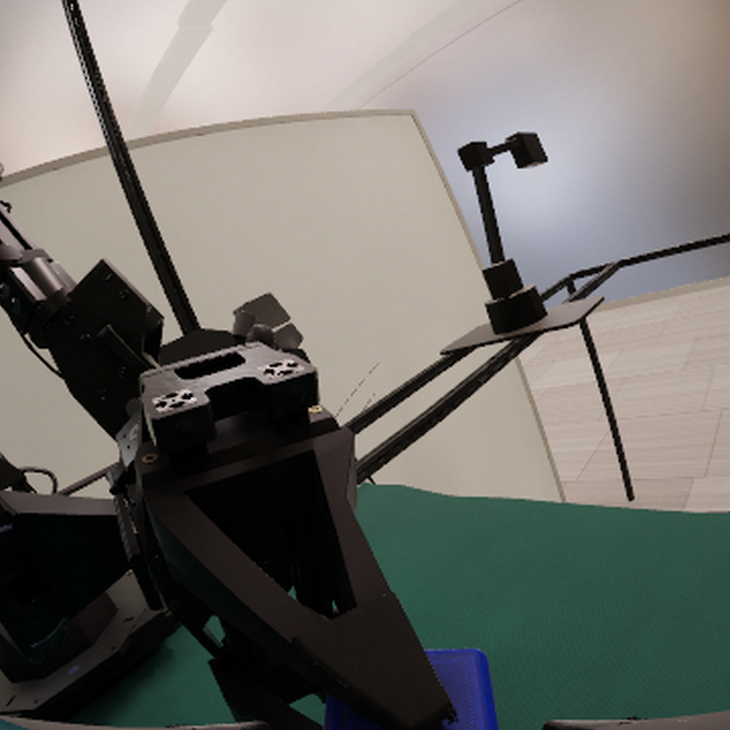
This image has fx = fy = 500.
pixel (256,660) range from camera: 15.0 cm.
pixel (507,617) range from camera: 24.2 cm.
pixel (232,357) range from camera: 14.8 cm.
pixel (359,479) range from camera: 54.0 cm.
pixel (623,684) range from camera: 16.3 cm.
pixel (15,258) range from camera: 24.4 cm.
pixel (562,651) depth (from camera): 19.9 cm.
